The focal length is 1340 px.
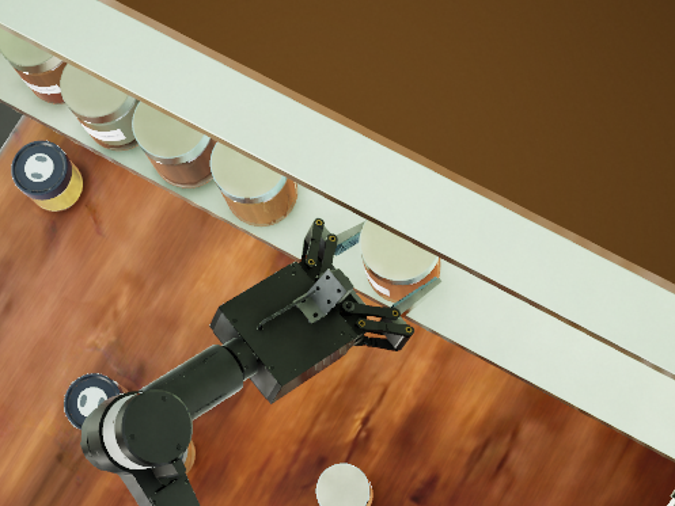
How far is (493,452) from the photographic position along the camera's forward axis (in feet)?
6.657

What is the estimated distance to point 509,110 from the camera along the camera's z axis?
0.817 m

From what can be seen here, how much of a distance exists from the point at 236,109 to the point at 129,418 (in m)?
0.276

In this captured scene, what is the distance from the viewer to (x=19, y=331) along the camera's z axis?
2.123m

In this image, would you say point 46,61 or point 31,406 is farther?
point 31,406

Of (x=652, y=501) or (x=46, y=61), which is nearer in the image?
(x=46, y=61)

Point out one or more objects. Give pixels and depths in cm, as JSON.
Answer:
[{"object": "yellow powder jar", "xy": [59, 202], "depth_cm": 212.1}]

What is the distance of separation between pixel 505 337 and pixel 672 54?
58.2 cm

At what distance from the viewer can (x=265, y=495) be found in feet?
6.684

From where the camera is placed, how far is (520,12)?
832 mm

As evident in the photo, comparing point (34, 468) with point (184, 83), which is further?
point (34, 468)

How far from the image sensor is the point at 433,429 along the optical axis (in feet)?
6.704

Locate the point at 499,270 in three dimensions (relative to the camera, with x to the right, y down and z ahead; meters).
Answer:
(0.130, 0.014, 1.080)

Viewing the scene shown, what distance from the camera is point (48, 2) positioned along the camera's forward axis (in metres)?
1.162

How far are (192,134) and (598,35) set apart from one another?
57.8 centimetres

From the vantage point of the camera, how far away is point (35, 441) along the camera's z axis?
208.1 cm

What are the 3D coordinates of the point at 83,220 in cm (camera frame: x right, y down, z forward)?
(-40.9, -5.3, 215.9)

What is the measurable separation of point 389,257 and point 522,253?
18.8 cm
